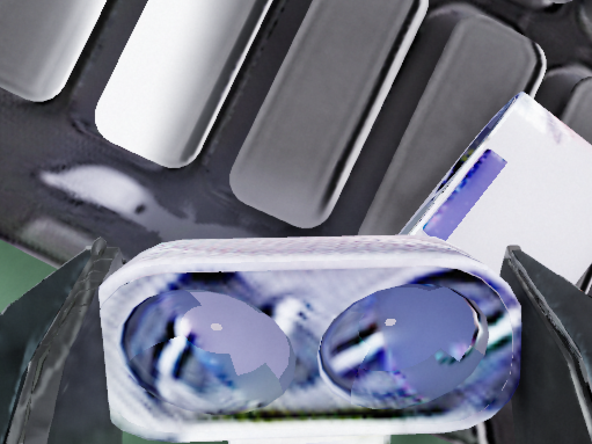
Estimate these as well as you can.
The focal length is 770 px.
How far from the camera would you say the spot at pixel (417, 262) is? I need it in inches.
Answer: approx. 3.9 inches
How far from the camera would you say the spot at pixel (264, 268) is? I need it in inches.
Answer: approx. 3.8 inches
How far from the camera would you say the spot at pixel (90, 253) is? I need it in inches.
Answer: approx. 4.2 inches
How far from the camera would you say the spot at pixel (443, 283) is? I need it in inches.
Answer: approx. 3.9 inches
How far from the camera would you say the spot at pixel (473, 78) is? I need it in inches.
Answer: approx. 6.9 inches
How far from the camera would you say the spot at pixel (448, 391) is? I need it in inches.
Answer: approx. 3.9 inches
